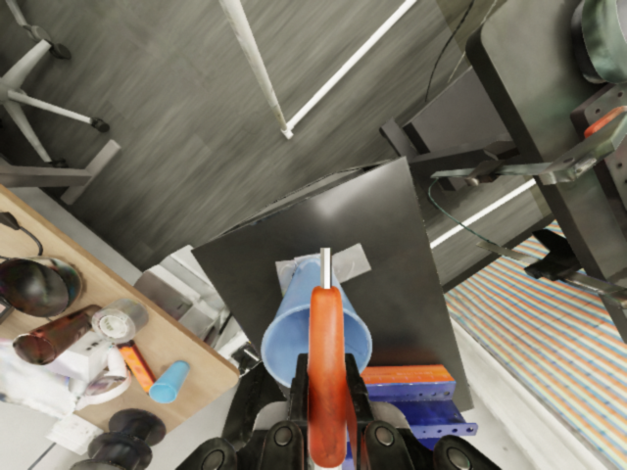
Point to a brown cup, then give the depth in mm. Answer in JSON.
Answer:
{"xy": [35, 347], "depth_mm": 472}

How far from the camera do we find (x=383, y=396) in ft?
1.02

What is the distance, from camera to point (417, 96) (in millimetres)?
1077

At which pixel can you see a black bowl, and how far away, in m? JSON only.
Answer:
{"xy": [48, 295], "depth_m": 0.541}

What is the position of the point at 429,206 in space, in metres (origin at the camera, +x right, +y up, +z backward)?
(0.752, 0.187, -1.247)

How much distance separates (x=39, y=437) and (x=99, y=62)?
1.63m

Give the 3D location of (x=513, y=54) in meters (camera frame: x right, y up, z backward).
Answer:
(0.222, 0.200, -0.213)

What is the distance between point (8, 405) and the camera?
0.65 m

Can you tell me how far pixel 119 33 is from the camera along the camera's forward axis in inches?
38.03

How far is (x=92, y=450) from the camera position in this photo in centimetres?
62.8

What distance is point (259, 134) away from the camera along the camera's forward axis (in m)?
1.11

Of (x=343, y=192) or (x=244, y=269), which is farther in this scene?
(x=244, y=269)

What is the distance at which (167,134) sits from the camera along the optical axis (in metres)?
1.09

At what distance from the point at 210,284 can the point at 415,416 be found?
1.16 m

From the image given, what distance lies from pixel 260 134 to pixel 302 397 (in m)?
1.25

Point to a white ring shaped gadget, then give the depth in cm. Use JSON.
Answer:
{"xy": [113, 361], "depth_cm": 57.9}

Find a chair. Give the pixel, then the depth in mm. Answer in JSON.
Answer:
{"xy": [14, 104], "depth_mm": 901}

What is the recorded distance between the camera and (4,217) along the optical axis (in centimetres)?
47.6

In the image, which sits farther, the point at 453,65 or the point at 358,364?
the point at 453,65

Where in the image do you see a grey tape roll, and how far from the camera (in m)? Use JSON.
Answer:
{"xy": [132, 315], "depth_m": 0.535}

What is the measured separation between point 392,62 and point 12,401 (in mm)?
1931

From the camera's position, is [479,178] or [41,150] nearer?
[479,178]
